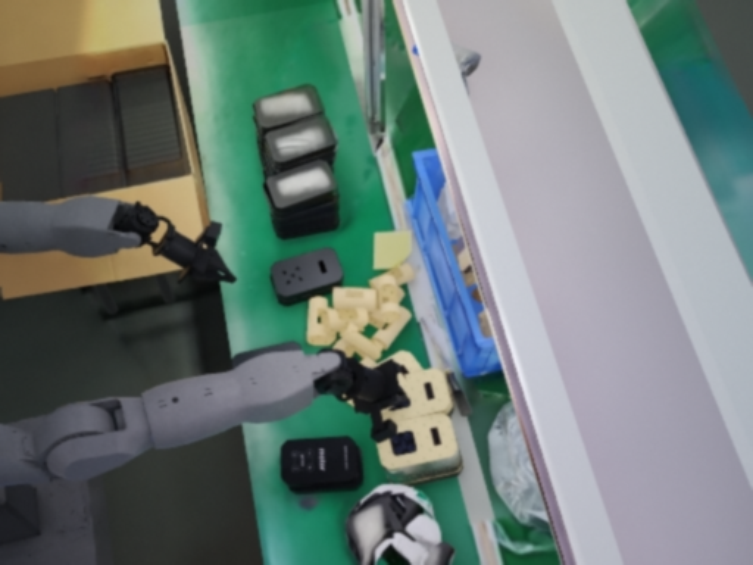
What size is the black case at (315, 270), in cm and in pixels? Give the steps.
Real span ≈ 15.0 cm
Opposite edges: (273, 283), (341, 263)
Apparent span = √((341 − 273)² + (283 − 263)²) = 71 px
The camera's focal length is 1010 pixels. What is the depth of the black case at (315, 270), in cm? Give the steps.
Distance = focal length × real span ÷ apparent span = 1010 × 15.0 ÷ 71 = 213.4 cm
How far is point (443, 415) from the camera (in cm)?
191.0
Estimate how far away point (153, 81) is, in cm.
241.1
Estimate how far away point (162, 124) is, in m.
2.35
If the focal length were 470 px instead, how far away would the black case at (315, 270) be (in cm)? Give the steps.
Distance = focal length × real span ÷ apparent span = 470 × 15.0 ÷ 71 = 99.3 cm
